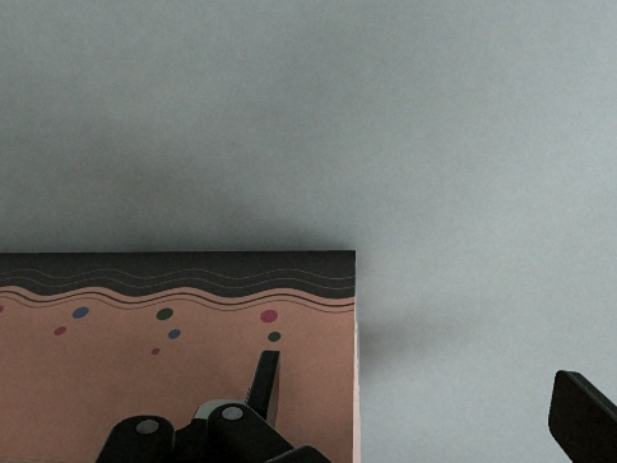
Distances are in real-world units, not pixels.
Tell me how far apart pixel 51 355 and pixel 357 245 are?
155 millimetres

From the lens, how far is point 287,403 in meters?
0.17

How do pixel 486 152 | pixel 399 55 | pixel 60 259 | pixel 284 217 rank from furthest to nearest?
pixel 60 259 → pixel 284 217 → pixel 486 152 → pixel 399 55

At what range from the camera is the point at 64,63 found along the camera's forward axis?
195mm

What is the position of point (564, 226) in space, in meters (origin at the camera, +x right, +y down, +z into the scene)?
(0.120, -0.003, 0.223)

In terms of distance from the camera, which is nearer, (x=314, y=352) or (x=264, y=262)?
(x=314, y=352)

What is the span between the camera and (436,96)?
0.19 meters

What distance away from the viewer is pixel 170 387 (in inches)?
7.16

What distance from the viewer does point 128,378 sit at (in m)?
0.19

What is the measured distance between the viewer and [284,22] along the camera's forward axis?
7.02 inches

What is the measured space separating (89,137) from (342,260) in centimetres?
14.0

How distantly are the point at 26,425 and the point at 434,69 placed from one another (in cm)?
21.3

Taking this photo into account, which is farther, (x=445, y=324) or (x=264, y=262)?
(x=445, y=324)

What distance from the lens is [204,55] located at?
188mm

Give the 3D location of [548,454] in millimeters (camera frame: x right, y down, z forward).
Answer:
(170, 159, 338)

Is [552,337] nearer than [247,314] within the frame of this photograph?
No

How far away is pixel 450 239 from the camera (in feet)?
0.77

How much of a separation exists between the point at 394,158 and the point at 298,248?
0.07 meters

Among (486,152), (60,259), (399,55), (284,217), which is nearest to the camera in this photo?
(399,55)

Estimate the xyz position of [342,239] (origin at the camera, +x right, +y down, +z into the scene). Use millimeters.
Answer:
(17, 4, 240)

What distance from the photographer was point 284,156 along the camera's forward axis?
0.701 feet

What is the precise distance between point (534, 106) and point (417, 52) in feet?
0.17

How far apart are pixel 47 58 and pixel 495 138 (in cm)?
19.9
